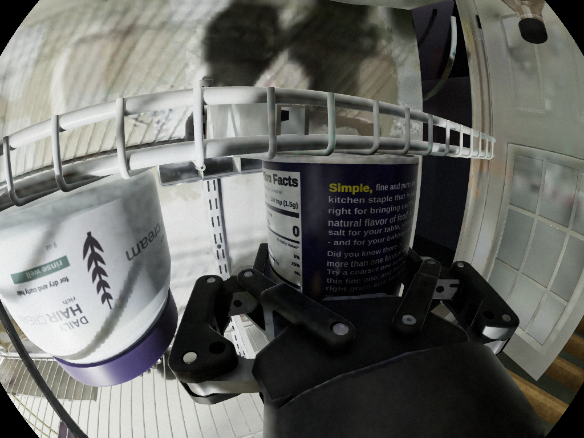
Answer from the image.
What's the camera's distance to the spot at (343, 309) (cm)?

8.7

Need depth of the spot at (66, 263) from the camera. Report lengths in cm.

4.5

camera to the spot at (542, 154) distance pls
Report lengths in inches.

22.2

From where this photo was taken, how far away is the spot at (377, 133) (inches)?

3.7

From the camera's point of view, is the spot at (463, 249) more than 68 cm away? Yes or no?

Yes.

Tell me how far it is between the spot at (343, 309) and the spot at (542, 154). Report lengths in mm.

1255

